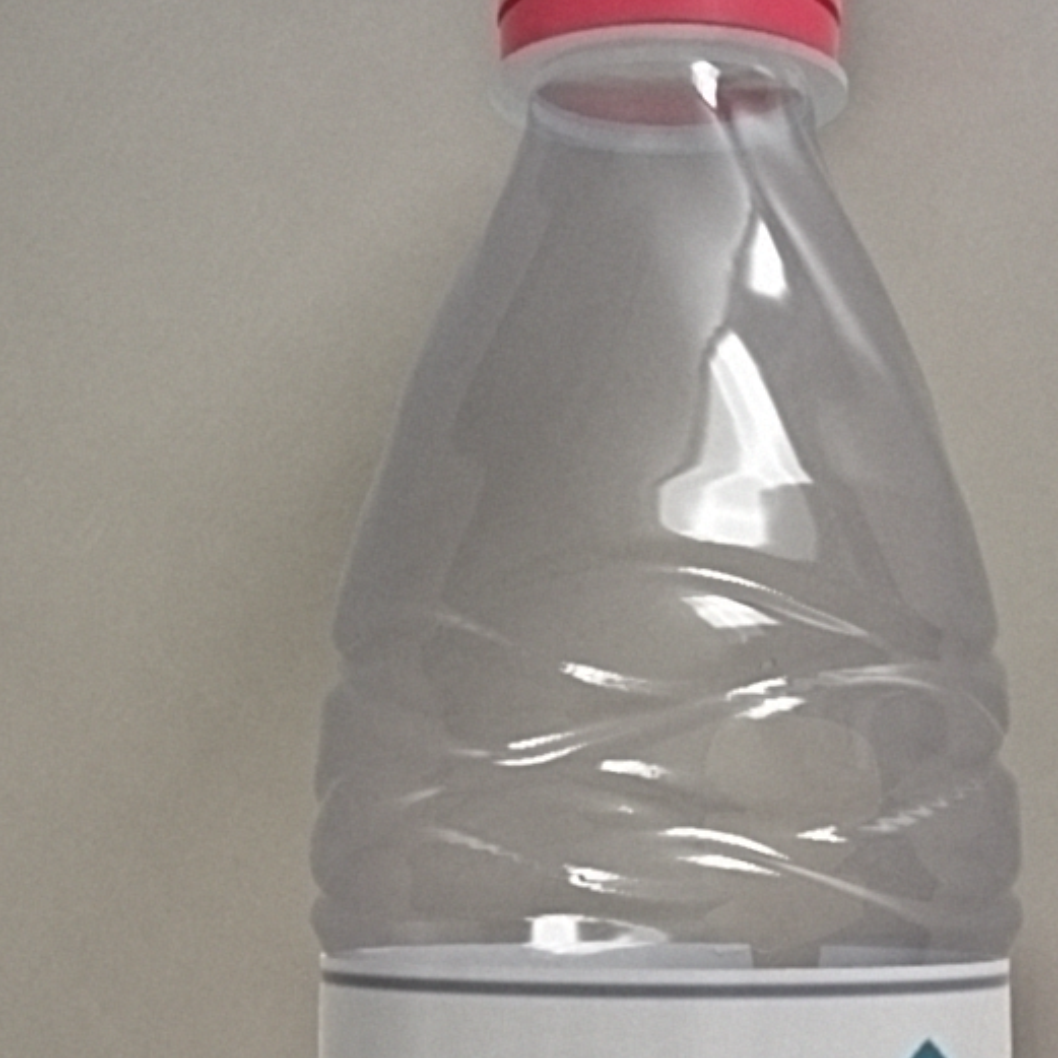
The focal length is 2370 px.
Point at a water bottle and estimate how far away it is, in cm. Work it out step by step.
Location: (606, 437)
Endpoints: (308, 836), (1022, 836)
Apparent size = 1022 - 308 = 714 px
True size ~ 6.0 cm
Distance = focal length * true size / apparent size = 2370 * 6.0 / 714 = 19.9 cm
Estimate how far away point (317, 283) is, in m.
0.26
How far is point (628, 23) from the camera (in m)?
0.20
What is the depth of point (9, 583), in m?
0.28
